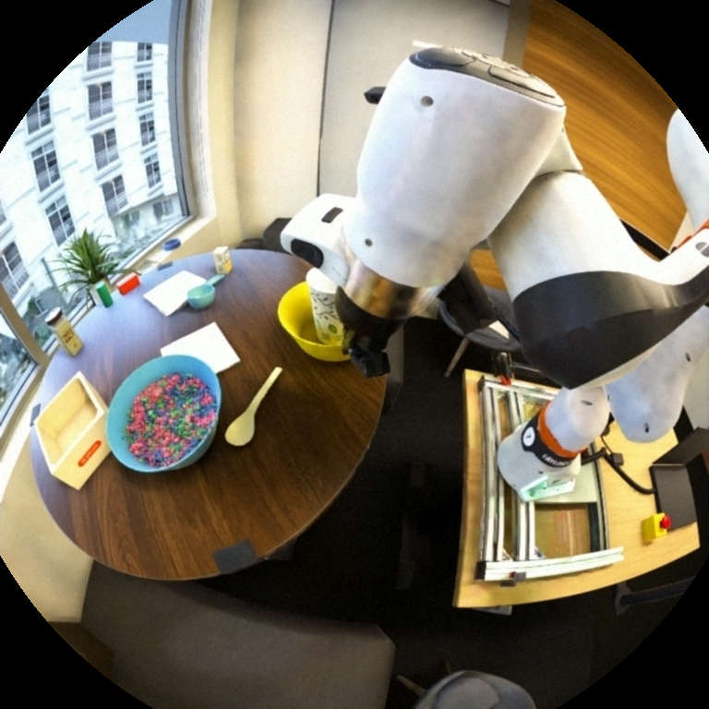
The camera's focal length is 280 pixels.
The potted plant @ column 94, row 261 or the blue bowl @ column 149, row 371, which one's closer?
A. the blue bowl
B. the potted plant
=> A.
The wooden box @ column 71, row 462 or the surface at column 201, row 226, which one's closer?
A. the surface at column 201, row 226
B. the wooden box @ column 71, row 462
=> B.
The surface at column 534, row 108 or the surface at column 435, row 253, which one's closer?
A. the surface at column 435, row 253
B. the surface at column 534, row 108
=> B.
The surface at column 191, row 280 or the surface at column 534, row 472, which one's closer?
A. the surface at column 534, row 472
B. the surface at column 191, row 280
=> A.
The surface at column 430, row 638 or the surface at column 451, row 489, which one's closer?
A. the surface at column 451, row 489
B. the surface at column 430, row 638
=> B.
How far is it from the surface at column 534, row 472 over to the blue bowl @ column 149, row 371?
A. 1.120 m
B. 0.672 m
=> B.
